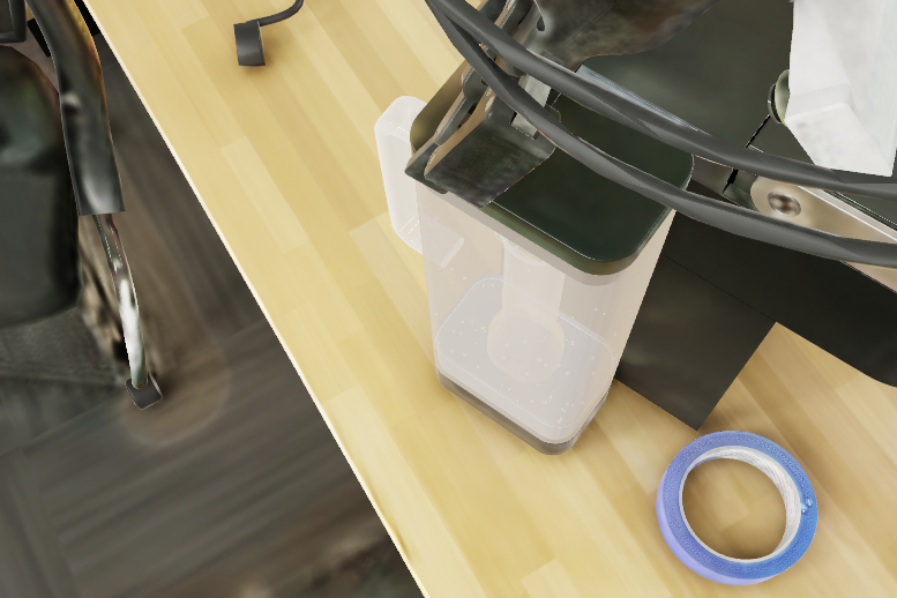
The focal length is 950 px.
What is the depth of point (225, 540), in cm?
144.0
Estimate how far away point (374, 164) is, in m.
0.799
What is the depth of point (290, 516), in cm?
144.8
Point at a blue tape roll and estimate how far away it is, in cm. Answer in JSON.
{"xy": [779, 561], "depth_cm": 63.6}
